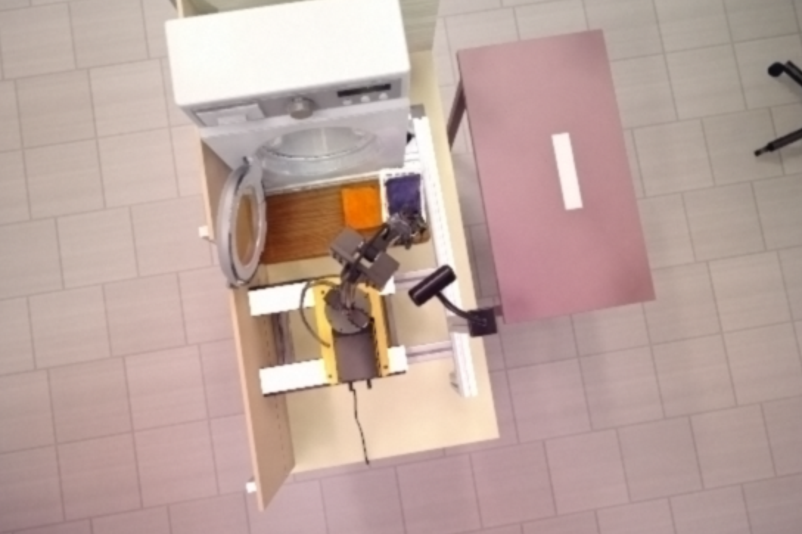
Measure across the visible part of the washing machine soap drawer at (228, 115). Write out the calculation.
Real span ≈ 10.0 cm
Edges: (202, 119), (262, 111)
Span in pixels = √((262 − 202)² + (119 − 111)²) = 61 px
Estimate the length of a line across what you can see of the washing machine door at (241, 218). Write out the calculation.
Real span ≈ 23.1 cm
Edges: (241, 165), (241, 286)
Span in pixels = 286 − 165 = 121 px
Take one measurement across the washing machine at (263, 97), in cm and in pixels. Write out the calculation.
Real span ≈ 36.4 cm
Edges: (181, 109), (409, 76)
Span in pixels = √((409 − 181)² + (109 − 76)²) = 230 px
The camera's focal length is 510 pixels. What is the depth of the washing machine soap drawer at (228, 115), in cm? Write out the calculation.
Distance from the camera = focal length × real span ÷ span in pixels = 510 × 10.0 ÷ 61 = 83.6 cm
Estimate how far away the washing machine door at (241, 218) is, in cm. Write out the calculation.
Distance from the camera = focal length × real span ÷ span in pixels = 510 × 23.1 ÷ 121 = 97.4 cm
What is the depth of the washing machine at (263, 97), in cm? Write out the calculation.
Distance from the camera = focal length × real span ÷ span in pixels = 510 × 36.4 ÷ 230 = 80.7 cm
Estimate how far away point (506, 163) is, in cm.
140.7
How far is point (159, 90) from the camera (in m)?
2.160
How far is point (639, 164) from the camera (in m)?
2.176
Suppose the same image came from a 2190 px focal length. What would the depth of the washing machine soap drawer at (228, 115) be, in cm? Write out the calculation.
Distance from the camera = focal length × real span ÷ span in pixels = 2190 × 10.0 ÷ 61 = 359.0 cm
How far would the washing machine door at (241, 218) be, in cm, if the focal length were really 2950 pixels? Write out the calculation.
Distance from the camera = focal length × real span ÷ span in pixels = 2950 × 23.1 ÷ 121 = 563.2 cm
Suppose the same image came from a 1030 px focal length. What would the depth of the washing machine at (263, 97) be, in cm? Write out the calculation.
Distance from the camera = focal length × real span ÷ span in pixels = 1030 × 36.4 ÷ 230 = 163.0 cm
